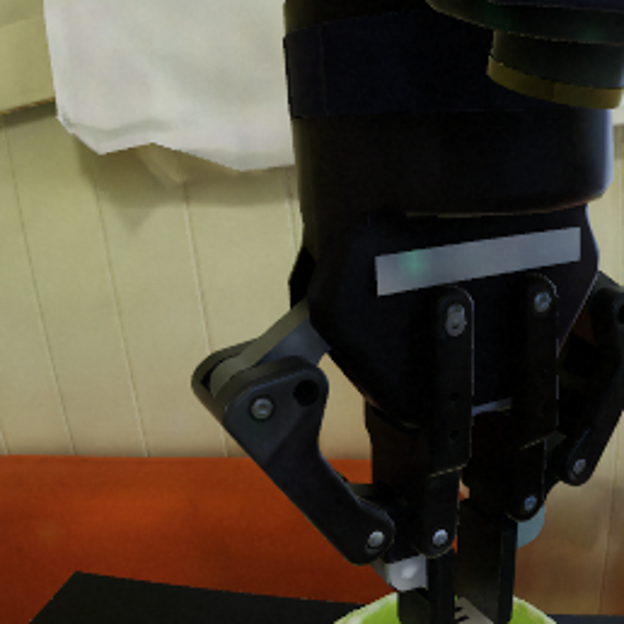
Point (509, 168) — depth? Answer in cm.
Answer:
13.4
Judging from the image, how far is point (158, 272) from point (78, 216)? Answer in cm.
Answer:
8.7
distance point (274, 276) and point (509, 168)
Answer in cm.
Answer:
46.5
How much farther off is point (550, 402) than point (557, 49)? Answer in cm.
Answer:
9.7
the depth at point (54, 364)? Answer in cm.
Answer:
66.0
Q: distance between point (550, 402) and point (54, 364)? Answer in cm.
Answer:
57.0
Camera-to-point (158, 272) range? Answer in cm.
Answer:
61.2
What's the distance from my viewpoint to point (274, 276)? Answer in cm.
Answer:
59.4
